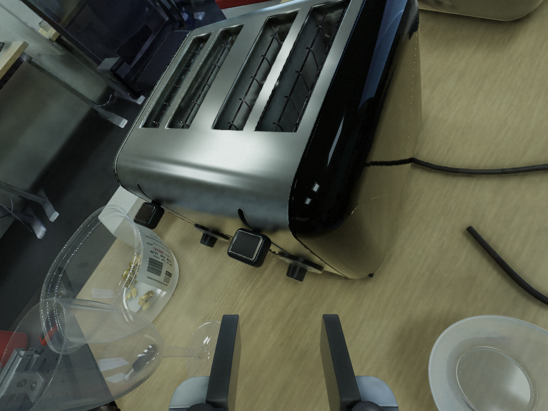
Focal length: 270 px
the surface at 244,311 camera distance	36 cm
the surface at 359,387–the surface at 244,311 distance	29 cm
more distant of the surface at 371,37 / the surface at 397,120	the surface at 397,120
the surface at 371,37 ↔ the surface at 243,84 distance	12 cm
